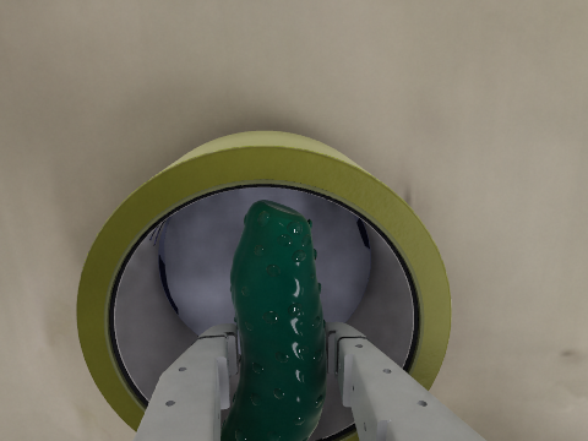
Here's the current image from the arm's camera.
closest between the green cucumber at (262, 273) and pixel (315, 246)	green cucumber at (262, 273)
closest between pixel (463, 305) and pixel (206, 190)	pixel (206, 190)
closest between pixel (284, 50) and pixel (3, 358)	pixel (284, 50)
